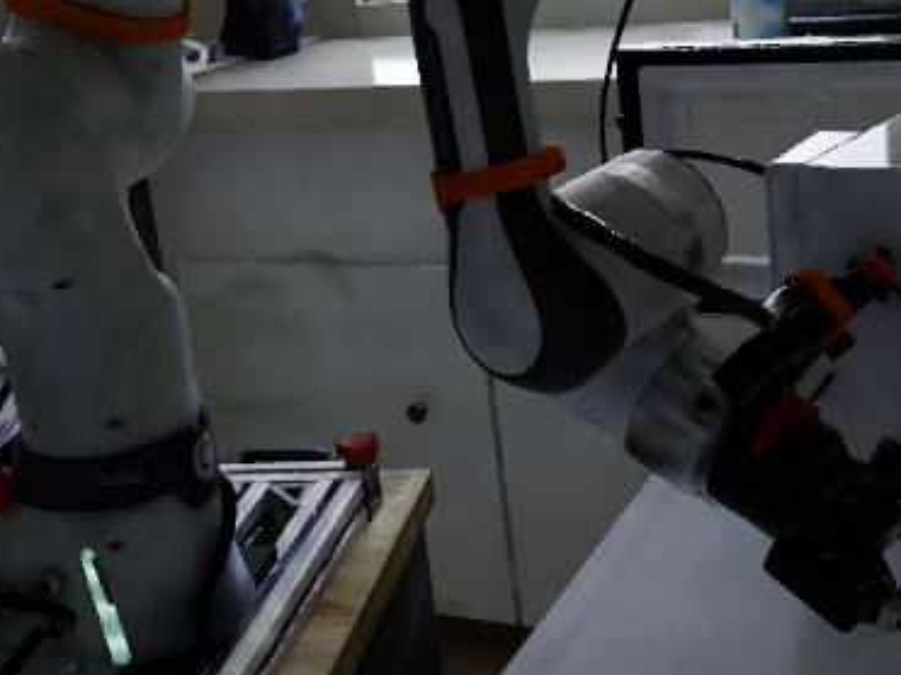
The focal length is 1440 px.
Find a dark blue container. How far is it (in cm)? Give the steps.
Position in the image: (268, 32)
Edges: (226, 7), (303, 16)
Apparent span = √((303 − 226)² + (16 − 7)²) = 78 px
Physical span ≈ 13.4 cm
Distance = focal length × physical span ÷ apparent span = 1440 × 13.4 ÷ 78 = 247.4 cm
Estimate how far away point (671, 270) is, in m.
0.701
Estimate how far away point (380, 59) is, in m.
2.382
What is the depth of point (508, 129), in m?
0.732
